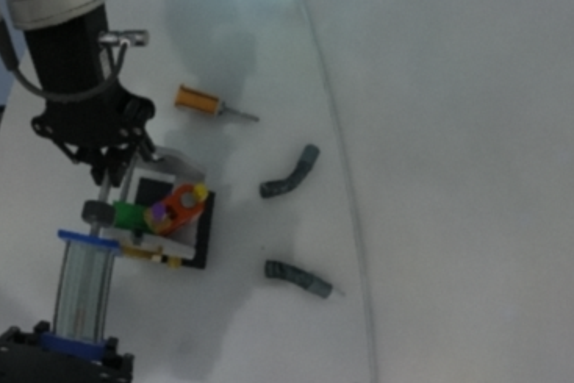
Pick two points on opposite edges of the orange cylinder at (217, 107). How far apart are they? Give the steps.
Physical size ≈ 14.0 cm
Edge pixels: (176, 94), (258, 121)
Size in pixels = √((258 − 176)² + (121 − 94)²) = 86 px
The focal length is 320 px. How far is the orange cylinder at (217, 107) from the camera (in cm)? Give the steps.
Distance = focal length × physical size / size in pixels = 320 × 14.0 / 86 = 52.1 cm
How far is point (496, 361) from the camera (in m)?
0.268
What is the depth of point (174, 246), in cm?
32.2
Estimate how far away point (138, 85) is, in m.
0.487
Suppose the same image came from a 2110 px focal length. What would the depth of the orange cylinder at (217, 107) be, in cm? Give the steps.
Distance = focal length × physical size / size in pixels = 2110 × 14.0 / 86 = 343.5 cm
